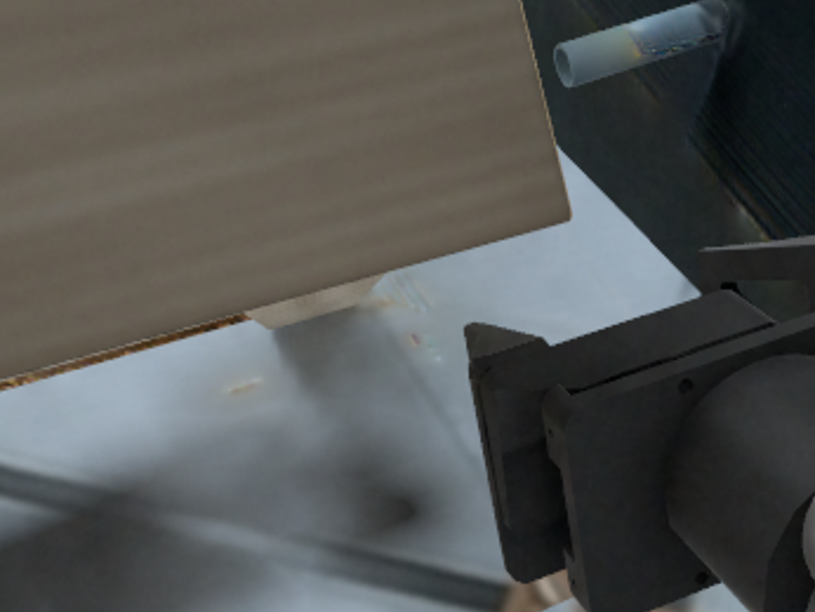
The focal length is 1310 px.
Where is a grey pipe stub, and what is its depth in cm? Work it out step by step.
Pixel: (604, 45)
Edges: (556, 68), (727, 14)
Apparent size = sqrt((727 - 556)^2 + (68 - 14)^2) = 179 px
Real size: about 9.0 cm
Depth = focal length * real size / apparent size = 1310 * 9.0 / 179 = 65.9 cm
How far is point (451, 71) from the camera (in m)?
0.23
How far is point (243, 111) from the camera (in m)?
0.22
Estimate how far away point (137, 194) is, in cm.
21.8
